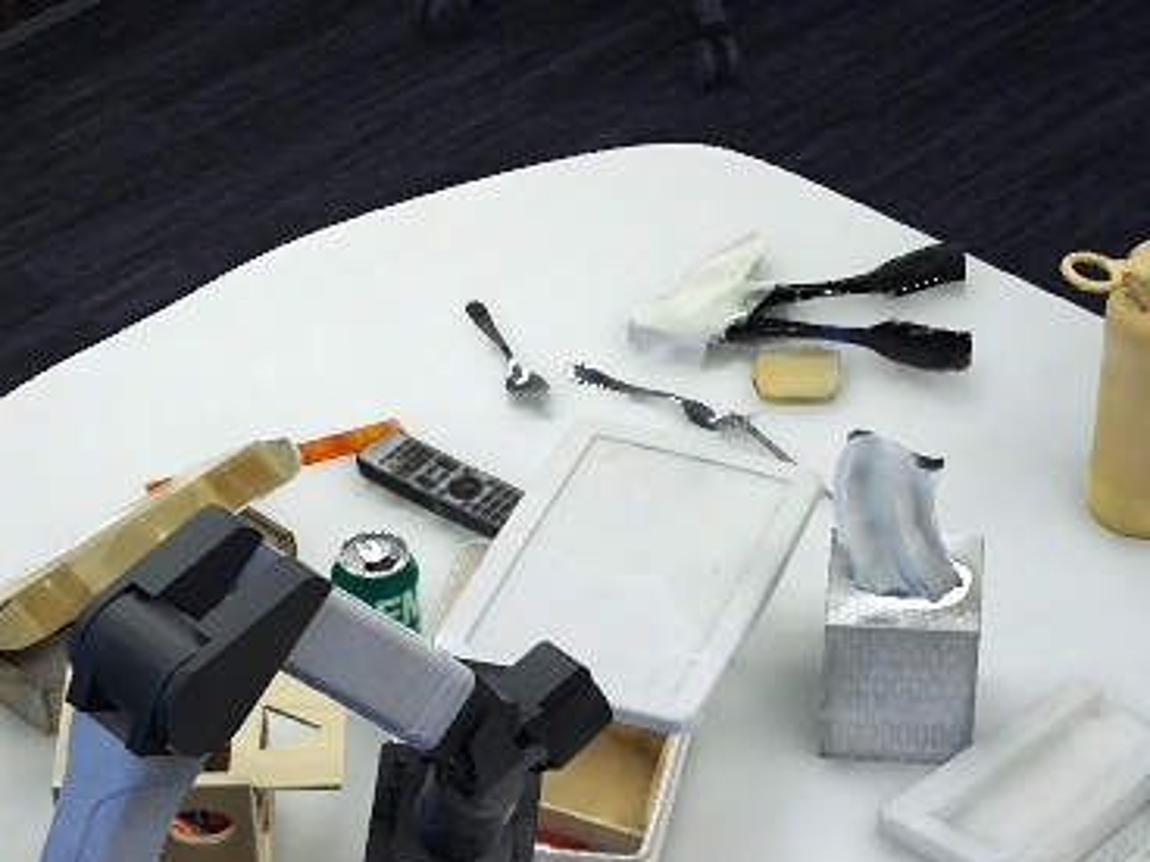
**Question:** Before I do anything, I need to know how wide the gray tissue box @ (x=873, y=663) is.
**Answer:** 0.4 ft.

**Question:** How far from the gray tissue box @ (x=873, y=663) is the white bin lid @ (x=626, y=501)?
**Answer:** 0.8 ft.

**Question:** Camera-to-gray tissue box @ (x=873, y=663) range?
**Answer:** 8.7 ft.

